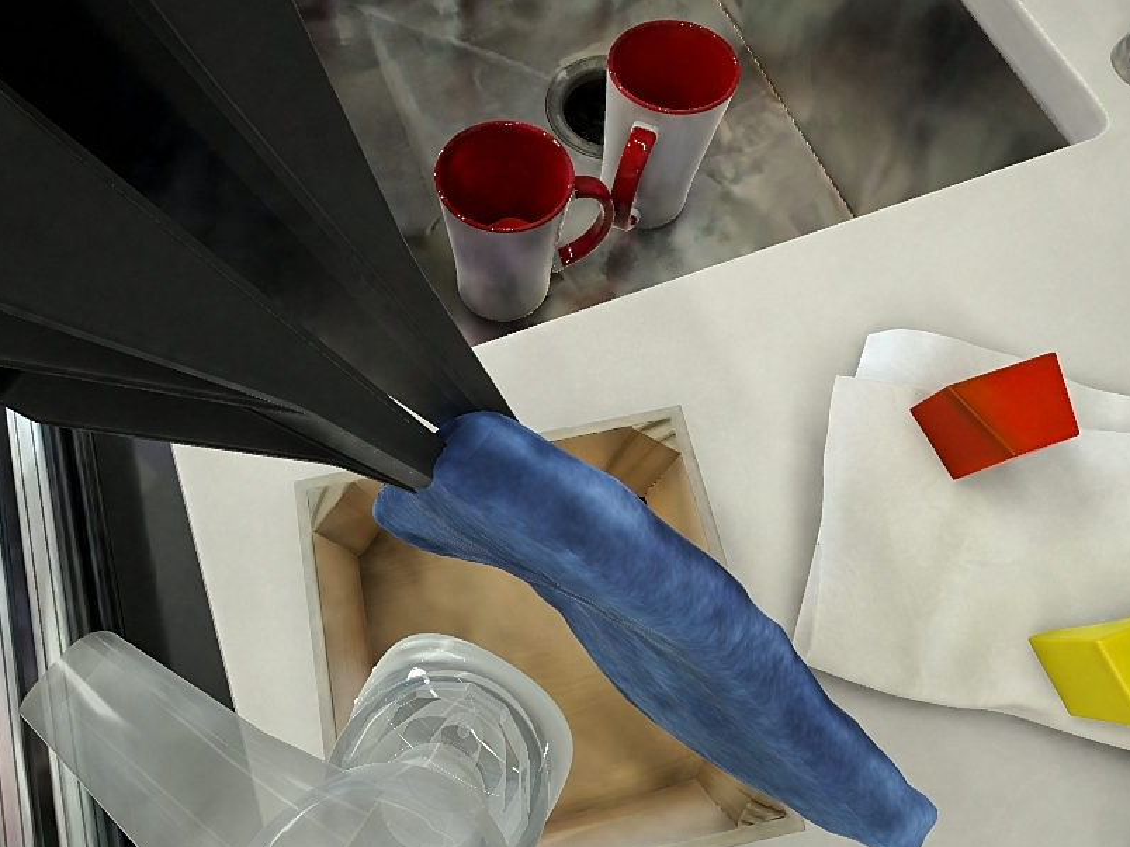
- Looking at the picture, what's the actual width of the red white mug at (501, 288) in inches? Round it. Spell it out.
- five inches
- I want to know how far the blue cloth is from the camera. Give it in inches. Round it. Spell it out.
- four inches
- Measure how far the red white mug at (501, 288) and the blue cloth at (768, 738) are from each other. Give it in inches. Round it. Spell it out.
- fifteen inches
